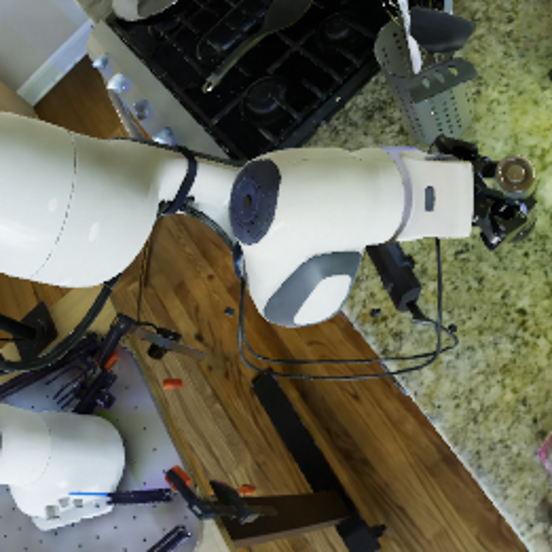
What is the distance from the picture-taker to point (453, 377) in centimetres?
73.9

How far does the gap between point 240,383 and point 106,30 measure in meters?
1.184

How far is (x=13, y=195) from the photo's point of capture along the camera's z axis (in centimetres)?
30.1

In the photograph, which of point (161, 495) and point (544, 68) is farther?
point (544, 68)

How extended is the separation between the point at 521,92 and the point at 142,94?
2.559ft

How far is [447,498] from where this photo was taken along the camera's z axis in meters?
1.498

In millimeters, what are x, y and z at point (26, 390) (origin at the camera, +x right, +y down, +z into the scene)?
(-435, 220, 938)

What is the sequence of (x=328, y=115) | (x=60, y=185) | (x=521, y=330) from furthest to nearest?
1. (x=328, y=115)
2. (x=521, y=330)
3. (x=60, y=185)

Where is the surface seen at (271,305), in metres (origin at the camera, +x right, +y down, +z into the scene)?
(-0.003, 0.026, 0.505)

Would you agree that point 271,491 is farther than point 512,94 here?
Yes

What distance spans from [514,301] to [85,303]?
0.703m

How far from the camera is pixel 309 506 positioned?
128.4cm

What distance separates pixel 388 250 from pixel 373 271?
270mm

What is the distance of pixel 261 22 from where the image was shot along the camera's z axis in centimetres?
106.8

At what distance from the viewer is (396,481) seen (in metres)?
1.572

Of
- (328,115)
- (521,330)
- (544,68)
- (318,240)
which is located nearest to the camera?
(318,240)

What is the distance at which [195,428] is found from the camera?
1880 mm

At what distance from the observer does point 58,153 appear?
0.324 m

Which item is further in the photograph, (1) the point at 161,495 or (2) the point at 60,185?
(1) the point at 161,495

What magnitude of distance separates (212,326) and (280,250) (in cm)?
156.7

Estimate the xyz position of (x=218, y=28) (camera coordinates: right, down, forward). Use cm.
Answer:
(-11.4, -54.0, 115.2)

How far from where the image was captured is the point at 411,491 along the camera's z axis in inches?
60.81

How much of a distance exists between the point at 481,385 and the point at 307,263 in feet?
1.271
